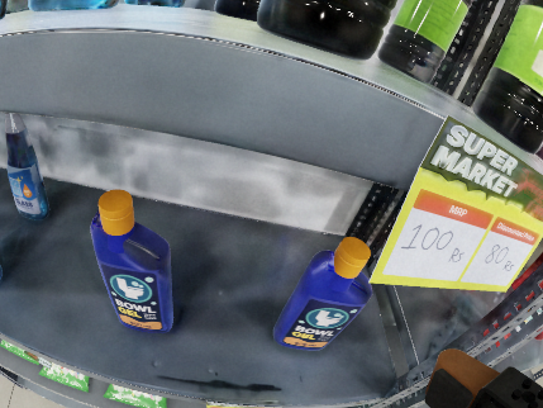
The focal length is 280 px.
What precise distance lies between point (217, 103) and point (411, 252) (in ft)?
0.293

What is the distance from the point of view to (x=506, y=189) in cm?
8.9

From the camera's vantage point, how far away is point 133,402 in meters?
0.516

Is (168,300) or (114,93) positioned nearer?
(114,93)

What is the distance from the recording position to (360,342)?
1.390 feet

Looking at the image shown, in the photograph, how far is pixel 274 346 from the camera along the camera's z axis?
1.287 feet

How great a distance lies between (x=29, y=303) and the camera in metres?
0.317

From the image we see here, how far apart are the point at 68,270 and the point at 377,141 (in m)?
0.510

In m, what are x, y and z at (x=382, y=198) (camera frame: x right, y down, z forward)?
(0.239, -0.014, 0.571)

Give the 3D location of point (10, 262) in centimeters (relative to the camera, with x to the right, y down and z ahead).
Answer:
(-48.4, 9.3, 35.2)

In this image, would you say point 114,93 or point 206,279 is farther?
point 206,279

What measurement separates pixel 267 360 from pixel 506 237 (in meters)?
0.367

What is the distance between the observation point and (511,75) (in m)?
0.132

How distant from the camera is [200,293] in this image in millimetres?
438

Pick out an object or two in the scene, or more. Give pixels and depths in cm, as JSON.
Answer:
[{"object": "blue gel bottle", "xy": [306, 317], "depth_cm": 33.0}, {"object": "black bottle", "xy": [523, 82], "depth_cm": 12.6}, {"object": "yellow green price tag", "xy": [451, 209], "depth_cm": 9.3}, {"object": "blue toilet cleaner bottle", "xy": [132, 271], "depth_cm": 27.0}]

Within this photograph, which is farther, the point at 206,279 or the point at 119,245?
the point at 206,279

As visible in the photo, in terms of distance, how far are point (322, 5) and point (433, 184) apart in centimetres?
9.1

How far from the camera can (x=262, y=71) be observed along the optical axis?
2.81 inches
